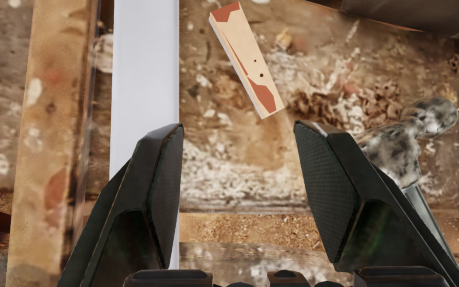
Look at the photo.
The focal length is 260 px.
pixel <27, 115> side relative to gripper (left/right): left
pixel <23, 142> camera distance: 5.8 inches
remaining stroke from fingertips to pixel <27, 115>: 1.6 inches
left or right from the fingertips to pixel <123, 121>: left
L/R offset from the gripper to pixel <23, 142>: left by 4.7 inches
